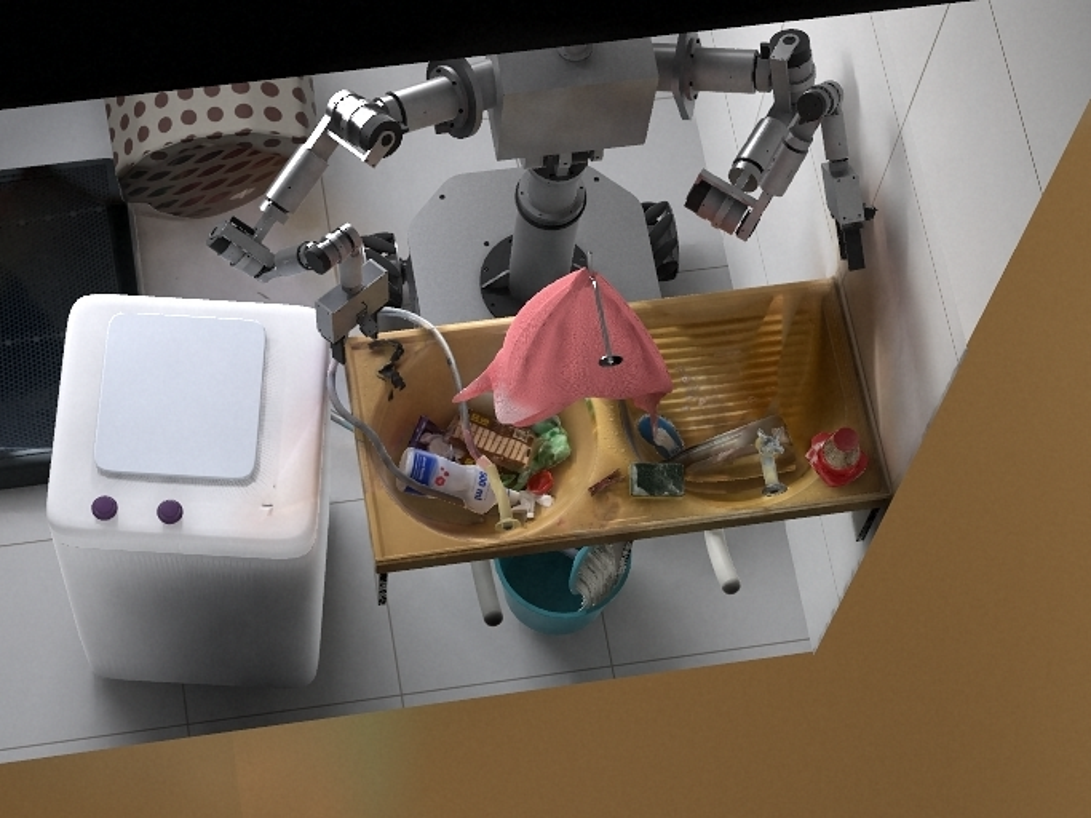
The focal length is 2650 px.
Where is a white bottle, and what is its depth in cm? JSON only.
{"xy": [449, 472], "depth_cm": 502.0}
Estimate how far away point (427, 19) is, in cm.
317.4
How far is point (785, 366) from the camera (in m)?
5.148
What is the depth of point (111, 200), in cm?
601.9
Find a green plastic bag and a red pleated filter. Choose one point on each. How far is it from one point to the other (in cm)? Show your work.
Green plastic bag: at (547, 440), depth: about 510.2 cm
Red pleated filter: at (839, 465), depth: about 494.0 cm
Difference in the image plane: about 54.3 cm
Depth difference = 510.2 - 494.0 = 16.2 cm
Total distance = sqrt(difference in the image plane^2 + depth difference^2) = sqrt(54.3^2 + 16.2^2) = 56.7 cm
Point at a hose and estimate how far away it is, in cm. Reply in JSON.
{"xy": [376, 438], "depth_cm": 494.8}
